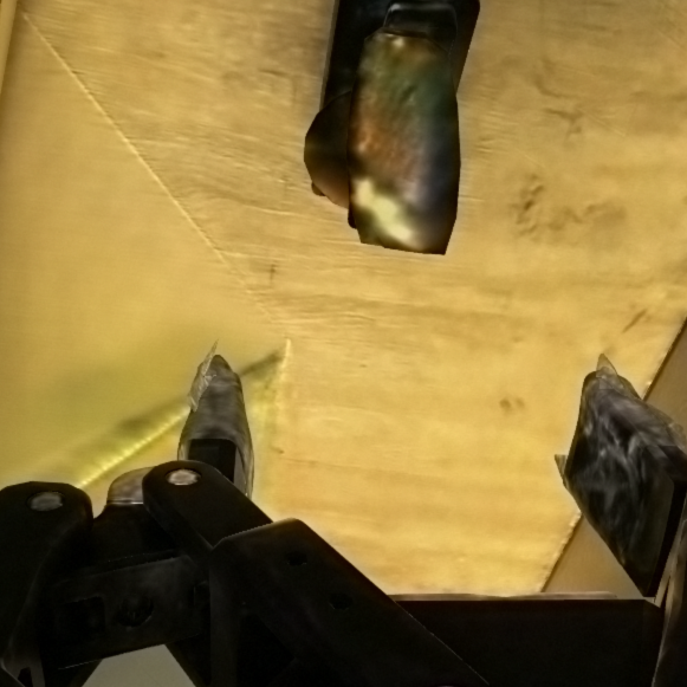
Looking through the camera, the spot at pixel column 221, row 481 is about 118mm away.
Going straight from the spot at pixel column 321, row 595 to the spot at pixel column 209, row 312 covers 508mm.
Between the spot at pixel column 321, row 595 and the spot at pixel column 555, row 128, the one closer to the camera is the spot at pixel column 321, row 595.
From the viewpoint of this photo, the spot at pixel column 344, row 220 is 536mm away.
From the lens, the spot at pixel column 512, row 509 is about 718mm away.
